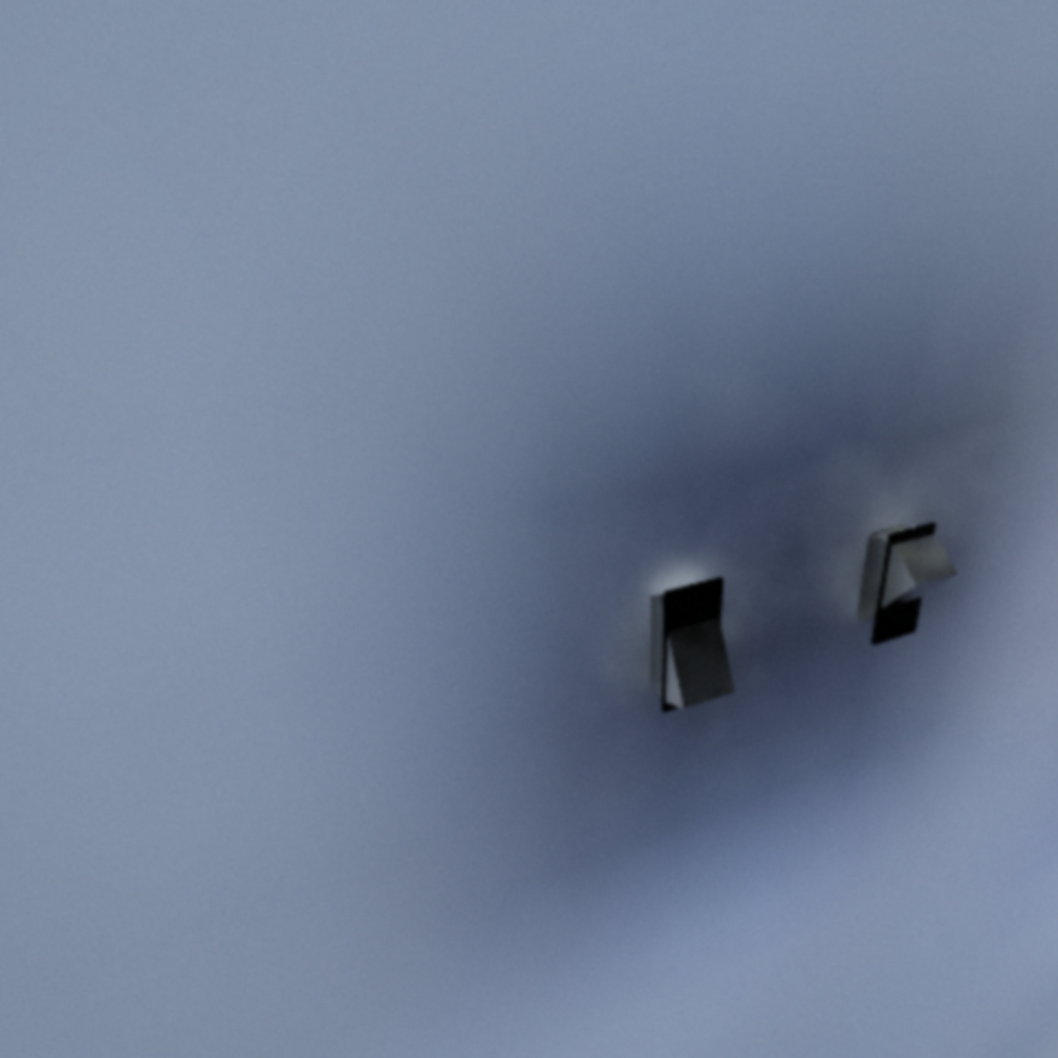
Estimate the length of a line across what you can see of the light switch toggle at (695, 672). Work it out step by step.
True span ~ 1.3 cm
Edges: (685, 626), (702, 702)
Span in pixels = sqrt((702 - 685)**2 + (702 - 626)**2) = 78 px
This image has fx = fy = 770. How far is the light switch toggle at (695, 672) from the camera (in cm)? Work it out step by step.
Depth = focal length * true span / span in pixels = 770 * 1.3 / 78 = 12.8 cm
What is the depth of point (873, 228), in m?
0.118
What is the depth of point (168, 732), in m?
0.103
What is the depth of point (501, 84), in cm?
8.8
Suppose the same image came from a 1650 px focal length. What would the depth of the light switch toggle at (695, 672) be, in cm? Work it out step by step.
Depth = focal length * true span / span in pixels = 1650 * 1.3 / 78 = 27.5 cm
